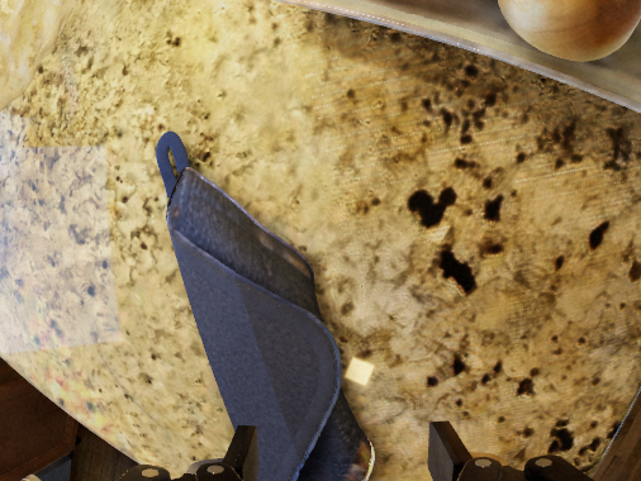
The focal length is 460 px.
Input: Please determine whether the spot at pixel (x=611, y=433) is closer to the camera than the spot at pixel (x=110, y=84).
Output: yes
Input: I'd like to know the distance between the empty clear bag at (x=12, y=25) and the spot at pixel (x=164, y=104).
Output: 0.163 meters
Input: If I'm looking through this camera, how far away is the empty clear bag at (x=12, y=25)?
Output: 0.284 meters
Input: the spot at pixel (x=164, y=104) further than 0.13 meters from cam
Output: yes
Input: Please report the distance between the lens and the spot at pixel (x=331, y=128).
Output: 0.270 meters
